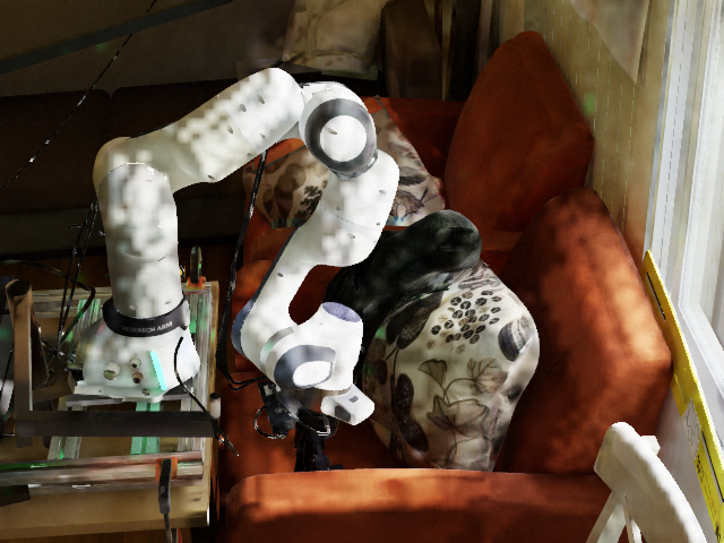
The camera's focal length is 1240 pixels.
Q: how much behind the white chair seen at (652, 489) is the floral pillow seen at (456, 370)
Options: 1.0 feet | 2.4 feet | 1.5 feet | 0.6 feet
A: 1.5 feet
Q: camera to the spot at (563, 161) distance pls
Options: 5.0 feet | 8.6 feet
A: 8.6 feet
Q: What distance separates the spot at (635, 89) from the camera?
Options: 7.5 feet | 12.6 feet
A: 7.5 feet
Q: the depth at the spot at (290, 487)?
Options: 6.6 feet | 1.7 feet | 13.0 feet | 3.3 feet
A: 6.6 feet
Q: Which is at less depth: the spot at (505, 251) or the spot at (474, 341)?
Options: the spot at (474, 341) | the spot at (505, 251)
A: the spot at (474, 341)
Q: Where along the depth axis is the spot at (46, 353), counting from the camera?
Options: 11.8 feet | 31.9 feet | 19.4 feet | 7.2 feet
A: 7.2 feet
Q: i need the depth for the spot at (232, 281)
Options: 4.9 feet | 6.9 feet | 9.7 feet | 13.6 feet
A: 6.9 feet
